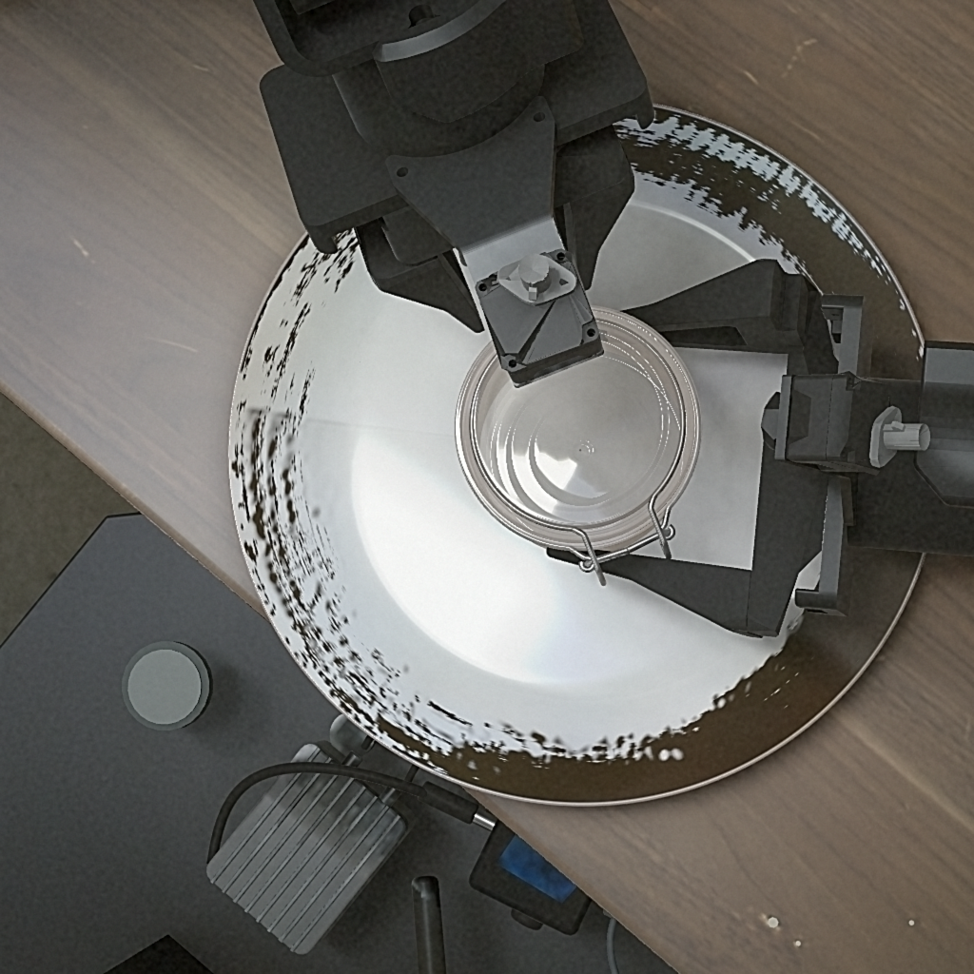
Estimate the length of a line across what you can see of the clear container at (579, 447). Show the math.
Actual span ~ 8.0 cm
Opposite edges: (525, 539), (651, 327)
Span in the image = sqrt((651 - 525)**2 + (539 - 327)**2) = 247 px
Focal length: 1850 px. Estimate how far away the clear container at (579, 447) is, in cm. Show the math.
Distance from the camera = focal length * actual span / span in the image = 1850 * 8.0 / 247 = 59.9 cm
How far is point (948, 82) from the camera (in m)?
0.703
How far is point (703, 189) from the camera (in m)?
0.699
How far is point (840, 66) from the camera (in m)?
0.707
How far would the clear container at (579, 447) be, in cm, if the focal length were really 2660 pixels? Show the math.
Distance from the camera = focal length * actual span / span in the image = 2660 * 8.0 / 247 = 86.2 cm
